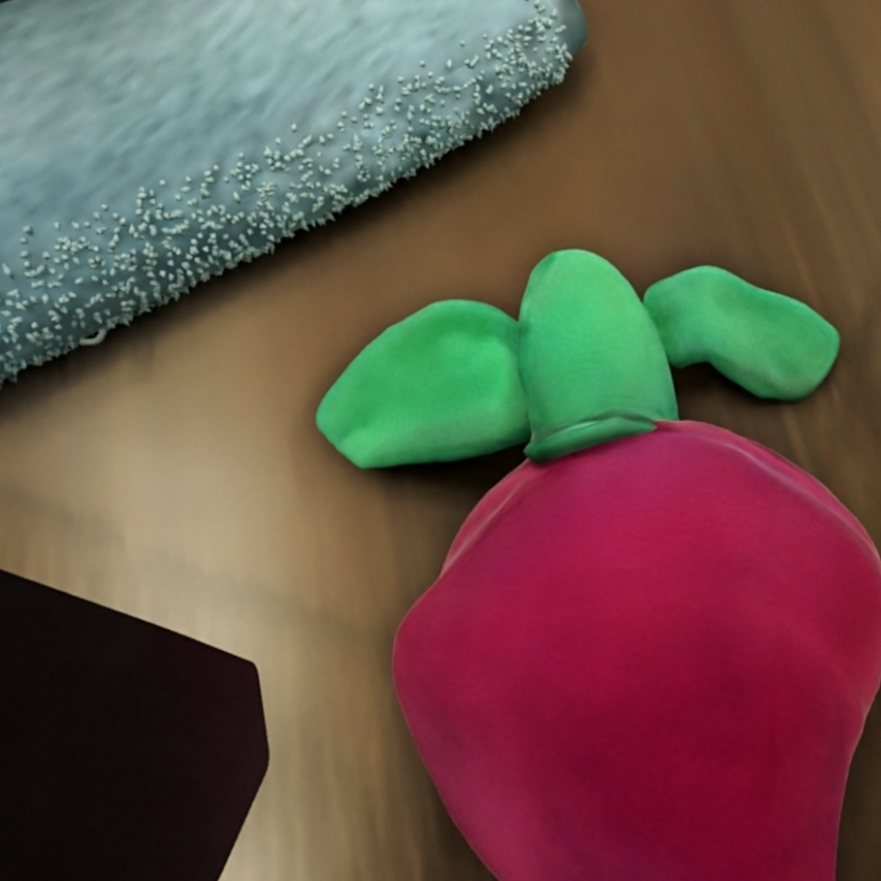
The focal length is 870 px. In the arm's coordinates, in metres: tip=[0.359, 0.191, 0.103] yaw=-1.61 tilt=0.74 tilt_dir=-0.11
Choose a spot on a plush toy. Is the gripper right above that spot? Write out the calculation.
Plush toy: at (695, 608)
Going straight down, the gripper lands at: (631, 715)
Gap right in the picture ≈ 0.007 m
Gap up in the picture ≈ 0.010 m
Picture right, in the arm's axes = (cos(yaw), sin(yaw)) = (cos(-1.61), sin(-1.61)) = (-0.039, -0.999)
Picture up, in the arm's axes = (-sin(yaw), cos(yaw)) = (0.999, -0.039)
Move = gap right · picture right + gap up · picture up = 0.007 · (-0.039, -0.999) + 0.010 · (0.999, -0.039) = (0.010, -0.007) m
New position = tip + move = (0.359, 0.191) + (0.010, -0.007) = (0.369, 0.184) m
Length of the move = √(0.010² + (-0.007)²) = 0.012 m
Lined up (within 0.02 m)? 0.012 < 0.02, so yes
